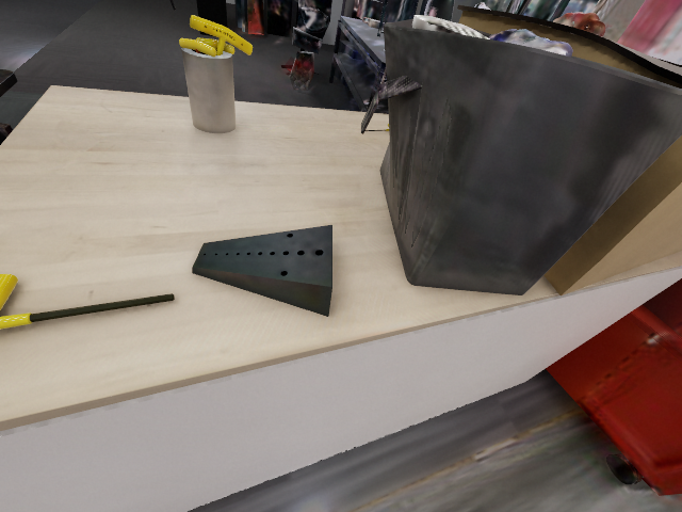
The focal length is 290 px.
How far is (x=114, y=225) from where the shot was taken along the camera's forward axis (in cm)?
43.7

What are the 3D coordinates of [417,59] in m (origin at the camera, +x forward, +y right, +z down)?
(0.344, 0.090, -0.233)

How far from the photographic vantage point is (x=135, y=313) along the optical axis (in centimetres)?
34.8

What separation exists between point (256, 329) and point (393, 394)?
40.1 cm

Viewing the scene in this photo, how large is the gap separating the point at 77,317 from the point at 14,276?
0.090m

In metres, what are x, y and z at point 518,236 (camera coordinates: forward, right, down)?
(0.405, 0.247, -0.027)

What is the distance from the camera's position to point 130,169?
1.767 ft

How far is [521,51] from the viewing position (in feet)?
0.843

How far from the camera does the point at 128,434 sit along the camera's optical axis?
1.133 feet

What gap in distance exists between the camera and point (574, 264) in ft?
1.639

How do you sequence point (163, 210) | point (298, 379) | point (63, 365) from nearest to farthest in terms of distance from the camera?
point (63, 365), point (298, 379), point (163, 210)

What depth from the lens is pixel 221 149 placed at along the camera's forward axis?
0.650 metres

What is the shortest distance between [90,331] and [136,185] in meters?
0.291

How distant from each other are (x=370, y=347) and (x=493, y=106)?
31.8 cm

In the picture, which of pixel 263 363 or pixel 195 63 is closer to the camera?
pixel 263 363

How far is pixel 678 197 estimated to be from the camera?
1.351 ft

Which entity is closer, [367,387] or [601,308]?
[367,387]
